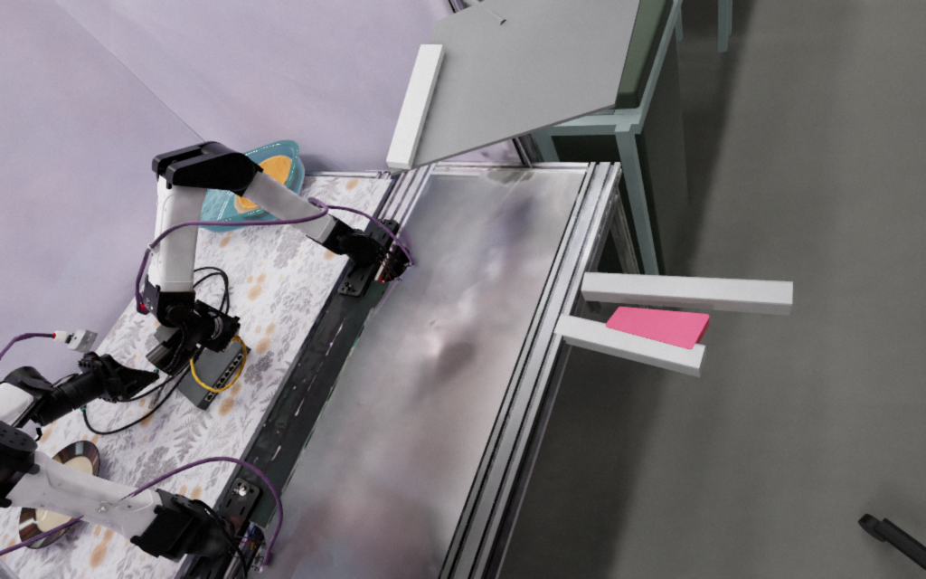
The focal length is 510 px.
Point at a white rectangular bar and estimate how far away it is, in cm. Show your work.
Pixel: (407, 139)
Edges: (397, 168), (433, 44)
Size in the image = √((433 − 397)² + (168 − 44)²) = 129 px
Real size ≈ 18.7 cm
Distance from the camera = focal length × real size ÷ size in the image = 510 × 18.7 ÷ 129 = 73.9 cm
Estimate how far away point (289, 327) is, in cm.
113.6
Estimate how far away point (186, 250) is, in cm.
82.8
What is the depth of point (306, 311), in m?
1.141
